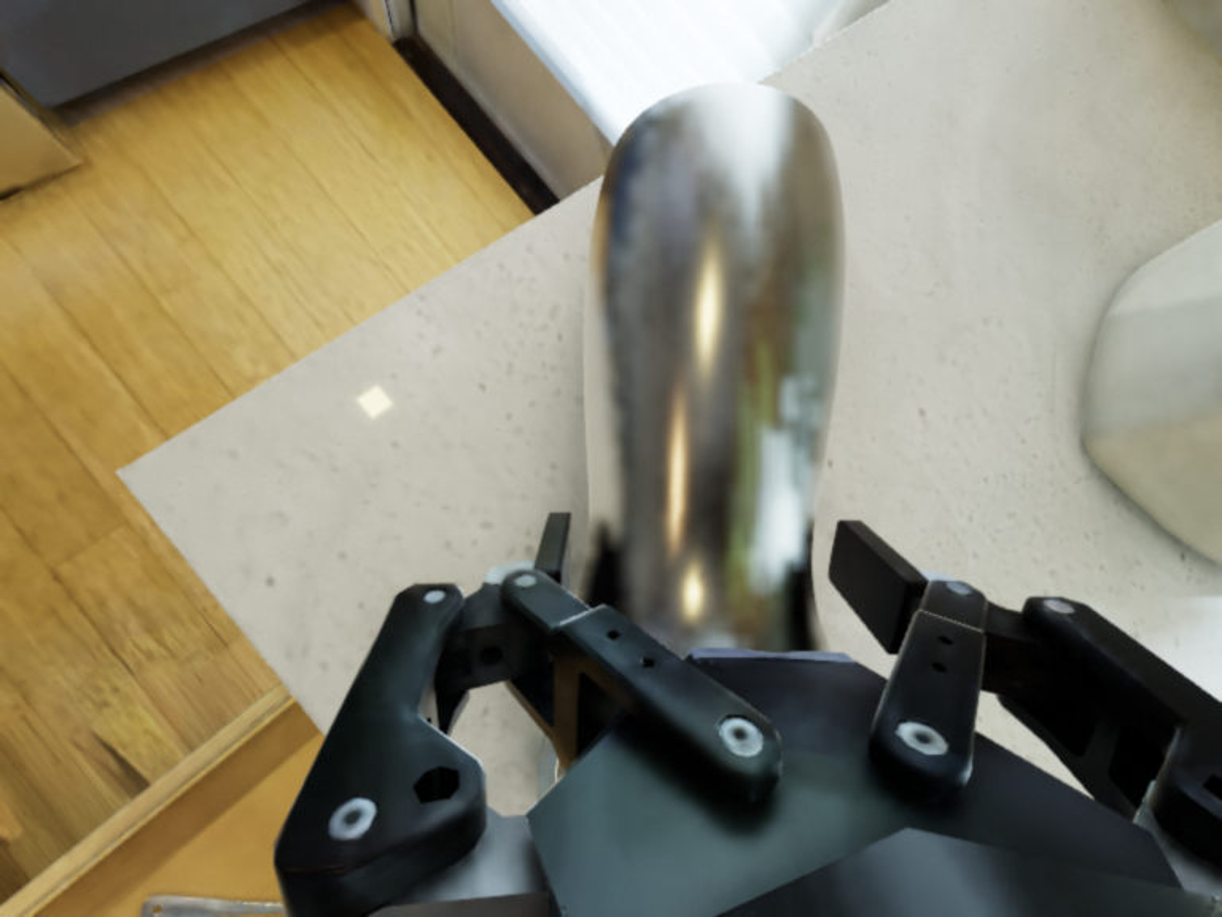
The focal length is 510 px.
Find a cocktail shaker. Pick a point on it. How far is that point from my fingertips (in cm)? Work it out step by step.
Where the fingertips would meet: pixel (695, 526), depth ≈ 17.1 cm
Cocktail shaker: pixel (748, 277), depth ≈ 13.0 cm
Forward = object depth − fingertip depth = 13.0 − 17.1 = -4.1 cm
Right of the fingertips ≈ 0.7 cm
Down from the fingertips ≈ -6.9 cm
Distance = √(forward² + right² + down²) = √((-4.1)² + 0.7² + (-6.9)²) = 8.1 cm
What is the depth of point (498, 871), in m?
0.064
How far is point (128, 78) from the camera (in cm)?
106.6
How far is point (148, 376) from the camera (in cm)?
100.0
